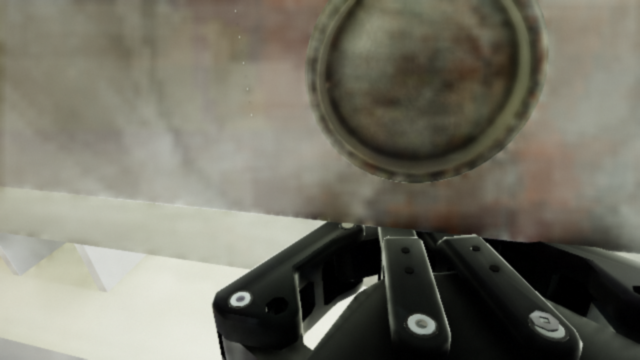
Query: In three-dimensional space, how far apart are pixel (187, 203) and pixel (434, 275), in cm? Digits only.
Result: 9.5
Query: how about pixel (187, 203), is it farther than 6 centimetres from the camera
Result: Yes
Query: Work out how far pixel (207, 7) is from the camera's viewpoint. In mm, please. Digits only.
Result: 94
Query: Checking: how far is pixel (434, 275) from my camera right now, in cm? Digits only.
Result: 9.5
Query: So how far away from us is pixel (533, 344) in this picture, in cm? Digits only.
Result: 6.5
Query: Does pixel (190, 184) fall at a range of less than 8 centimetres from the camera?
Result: No
